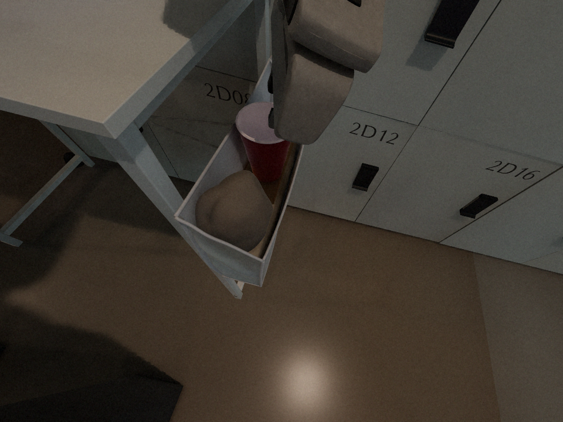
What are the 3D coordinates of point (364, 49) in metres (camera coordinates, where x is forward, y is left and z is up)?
(0.146, -0.057, 0.108)

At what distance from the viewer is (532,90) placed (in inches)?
14.49

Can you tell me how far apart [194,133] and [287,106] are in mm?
672

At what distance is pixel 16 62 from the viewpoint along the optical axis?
0.19m

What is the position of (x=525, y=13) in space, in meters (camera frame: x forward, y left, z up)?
(0.298, -0.379, 0.306)

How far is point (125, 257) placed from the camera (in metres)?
0.91

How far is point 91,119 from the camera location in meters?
0.17

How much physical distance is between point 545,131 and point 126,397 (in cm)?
105.4

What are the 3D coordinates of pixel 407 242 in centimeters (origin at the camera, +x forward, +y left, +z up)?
(93.1, -56.2, -14.0)

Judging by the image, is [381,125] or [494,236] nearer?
[381,125]

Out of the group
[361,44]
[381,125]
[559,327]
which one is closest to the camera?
[361,44]

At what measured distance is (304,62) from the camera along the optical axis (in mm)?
157

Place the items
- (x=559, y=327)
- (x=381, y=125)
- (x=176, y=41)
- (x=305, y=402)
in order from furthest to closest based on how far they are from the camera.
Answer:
(x=559, y=327)
(x=305, y=402)
(x=381, y=125)
(x=176, y=41)

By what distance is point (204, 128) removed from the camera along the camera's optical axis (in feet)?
2.43

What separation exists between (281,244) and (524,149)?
2.576 feet

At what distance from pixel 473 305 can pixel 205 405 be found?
3.249ft

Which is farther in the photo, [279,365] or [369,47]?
[279,365]

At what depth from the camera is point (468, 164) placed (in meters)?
0.55

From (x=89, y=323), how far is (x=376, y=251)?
3.260 ft

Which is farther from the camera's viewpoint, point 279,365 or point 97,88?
point 279,365

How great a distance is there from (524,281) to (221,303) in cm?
125.2

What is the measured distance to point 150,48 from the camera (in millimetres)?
207

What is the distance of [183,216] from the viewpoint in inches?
11.97
